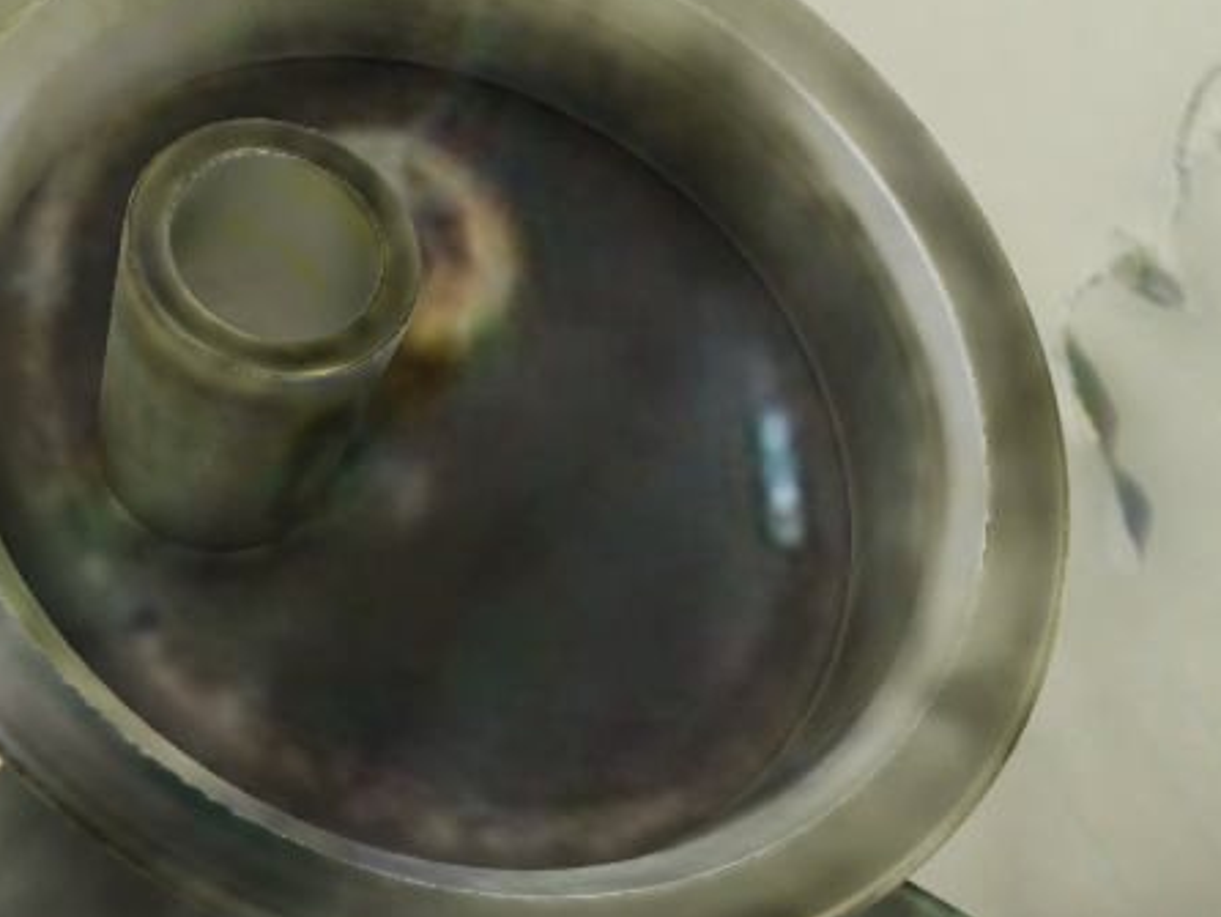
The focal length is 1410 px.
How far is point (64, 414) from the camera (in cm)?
15.6
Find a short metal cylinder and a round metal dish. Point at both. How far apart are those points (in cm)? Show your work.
Short metal cylinder: at (294, 266), depth ≈ 14.2 cm
Round metal dish: at (702, 458), depth ≈ 17.8 cm
Difference across the image ≈ 5.1 cm
Depth difference = 17.8 - 14.2 = 3.6 cm
Straight-line distance = sqrt(difference across the image^2 + depth difference^2) = sqrt(5.1^2 + 3.6^2) = 6.2 cm
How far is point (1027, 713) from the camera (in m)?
0.15
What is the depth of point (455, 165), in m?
0.18
